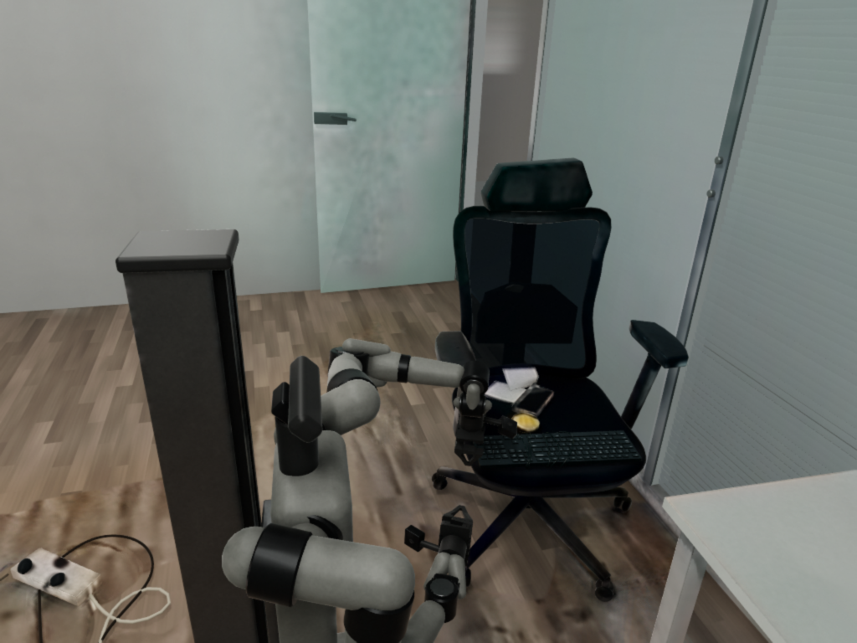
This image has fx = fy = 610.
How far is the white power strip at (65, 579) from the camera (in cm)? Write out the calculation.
Real size ≈ 23.6 cm
Edge pixels: (20, 560), (93, 592)
Size in pixels = √((93 − 20)² + (592 − 560)²) = 80 px
Distance = focal length × real size / size in pixels = 610 × 23.6 / 80 = 179.9 cm
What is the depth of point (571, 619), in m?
1.718
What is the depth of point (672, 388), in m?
1.970
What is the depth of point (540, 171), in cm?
177.0
